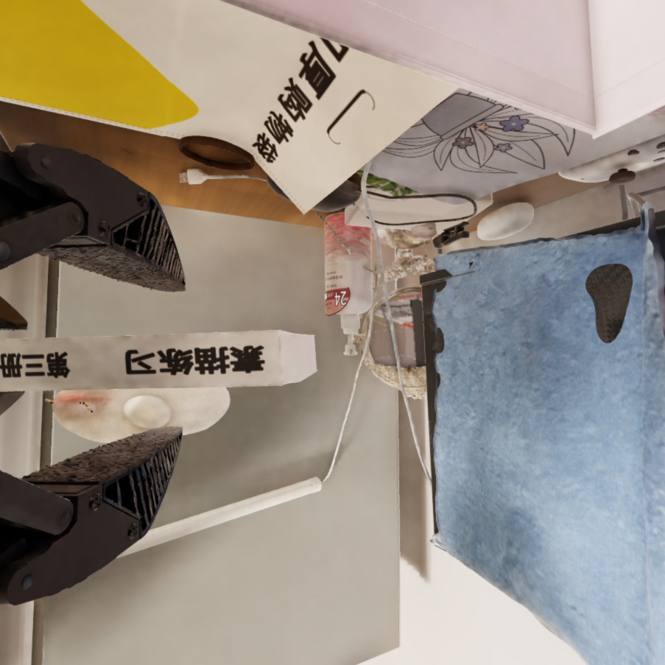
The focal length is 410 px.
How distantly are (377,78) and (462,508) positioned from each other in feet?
1.43

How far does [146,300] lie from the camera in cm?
50.8

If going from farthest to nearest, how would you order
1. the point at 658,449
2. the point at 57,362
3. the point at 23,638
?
the point at 23,638, the point at 658,449, the point at 57,362

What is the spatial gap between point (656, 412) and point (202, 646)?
1.861 ft

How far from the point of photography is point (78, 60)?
0.844 feet

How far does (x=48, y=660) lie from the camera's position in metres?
0.46

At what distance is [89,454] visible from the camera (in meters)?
0.15

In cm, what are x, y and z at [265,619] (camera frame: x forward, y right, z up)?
(55.6, -8.8, -38.2)

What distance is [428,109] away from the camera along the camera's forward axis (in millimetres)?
223

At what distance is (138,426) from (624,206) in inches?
16.63

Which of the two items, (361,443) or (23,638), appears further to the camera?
(361,443)

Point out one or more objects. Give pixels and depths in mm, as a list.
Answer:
- brown elastic band [238, 149]: 351 mm
- light bar [258, 502]: 537 mm
- white cable [375, 232]: 463 mm
- thick white book [191, 352]: 170 mm
- blue towel [566, 455]: 328 mm

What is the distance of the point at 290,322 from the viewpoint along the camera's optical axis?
0.59 metres

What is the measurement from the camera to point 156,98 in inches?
11.57

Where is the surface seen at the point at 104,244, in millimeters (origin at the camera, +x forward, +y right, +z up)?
(124, -68, 26)

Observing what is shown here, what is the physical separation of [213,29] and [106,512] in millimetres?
249

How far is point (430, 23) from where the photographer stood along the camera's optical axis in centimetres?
11.1

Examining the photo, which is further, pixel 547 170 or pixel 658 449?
pixel 547 170
